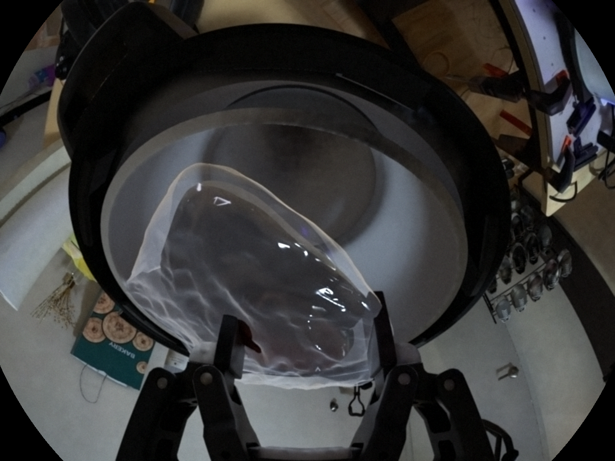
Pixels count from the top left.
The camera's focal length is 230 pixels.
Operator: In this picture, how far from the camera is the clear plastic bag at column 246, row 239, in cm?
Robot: 7.7 cm
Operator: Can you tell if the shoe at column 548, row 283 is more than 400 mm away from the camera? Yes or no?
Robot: yes
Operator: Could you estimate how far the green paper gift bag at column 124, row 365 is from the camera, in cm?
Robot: 41.7 cm
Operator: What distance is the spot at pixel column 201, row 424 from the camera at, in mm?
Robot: 534 mm
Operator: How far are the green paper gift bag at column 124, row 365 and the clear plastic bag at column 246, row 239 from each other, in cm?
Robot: 69.5 cm
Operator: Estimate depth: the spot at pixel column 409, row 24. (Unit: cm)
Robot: 64.6 cm
